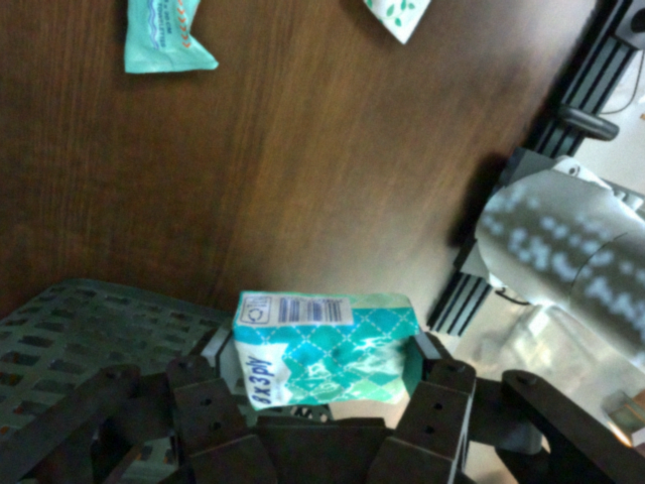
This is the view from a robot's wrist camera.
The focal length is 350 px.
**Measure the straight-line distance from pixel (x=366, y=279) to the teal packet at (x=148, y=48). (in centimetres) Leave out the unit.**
37.1

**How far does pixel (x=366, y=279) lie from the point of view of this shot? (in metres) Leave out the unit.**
0.502

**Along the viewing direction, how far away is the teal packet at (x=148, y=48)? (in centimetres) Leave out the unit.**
31.7

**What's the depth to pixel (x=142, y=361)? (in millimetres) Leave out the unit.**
331

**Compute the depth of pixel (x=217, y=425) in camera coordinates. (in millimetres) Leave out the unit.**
72

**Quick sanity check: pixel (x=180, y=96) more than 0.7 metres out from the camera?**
no

